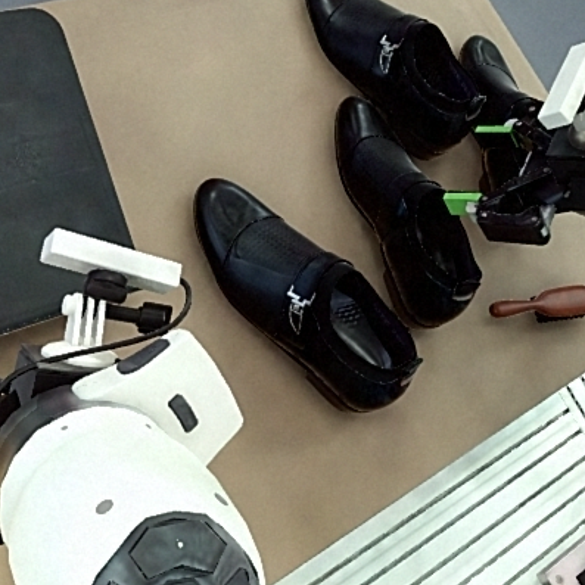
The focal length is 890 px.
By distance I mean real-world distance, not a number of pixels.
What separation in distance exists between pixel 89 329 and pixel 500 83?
0.703 m

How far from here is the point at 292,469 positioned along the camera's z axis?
32.10 inches

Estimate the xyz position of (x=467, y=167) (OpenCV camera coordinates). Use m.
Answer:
(0.209, -0.149, 1.050)

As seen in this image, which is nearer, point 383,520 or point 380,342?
point 380,342

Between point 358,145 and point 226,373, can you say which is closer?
point 226,373

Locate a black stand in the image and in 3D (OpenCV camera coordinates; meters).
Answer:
(5, 123), at (-0.230, -0.136, 0.707)

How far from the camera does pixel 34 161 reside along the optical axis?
28.20 inches

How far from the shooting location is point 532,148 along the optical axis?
31.12 inches

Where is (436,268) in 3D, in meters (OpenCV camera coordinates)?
(0.139, -0.023, 0.854)

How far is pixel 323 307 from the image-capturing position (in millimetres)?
785

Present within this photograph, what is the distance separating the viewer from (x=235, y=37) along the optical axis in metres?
0.974

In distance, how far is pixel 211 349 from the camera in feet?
2.706

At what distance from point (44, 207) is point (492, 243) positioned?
529 mm

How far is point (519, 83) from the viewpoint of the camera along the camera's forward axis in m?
1.145

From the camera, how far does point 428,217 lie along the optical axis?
0.961m

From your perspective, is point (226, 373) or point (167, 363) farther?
point (226, 373)

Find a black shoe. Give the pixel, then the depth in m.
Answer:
(302, 289), 0.798 m

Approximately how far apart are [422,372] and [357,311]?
117 millimetres

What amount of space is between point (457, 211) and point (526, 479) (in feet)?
1.423

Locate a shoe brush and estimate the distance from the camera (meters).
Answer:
[556, 302], 0.987 meters
